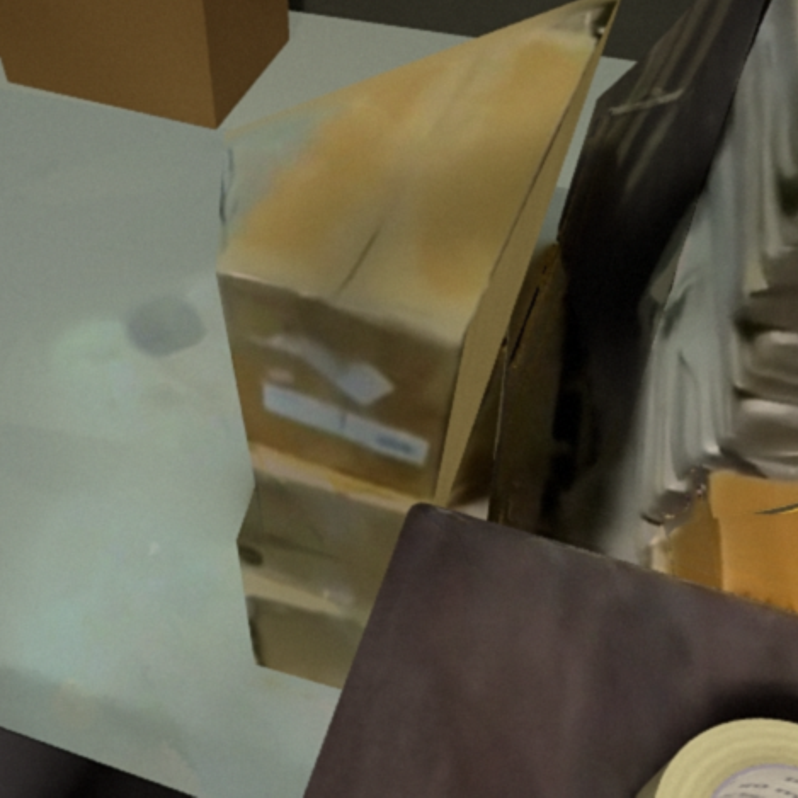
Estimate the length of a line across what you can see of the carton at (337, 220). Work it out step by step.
Actual size ≈ 31.3 cm
Edges: (221, 180), (522, 284)
Size in the image = √((522 - 221)² + (284 - 180)²) = 318 px
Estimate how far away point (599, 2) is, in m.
0.979
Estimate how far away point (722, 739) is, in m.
0.347
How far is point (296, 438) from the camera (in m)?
0.829
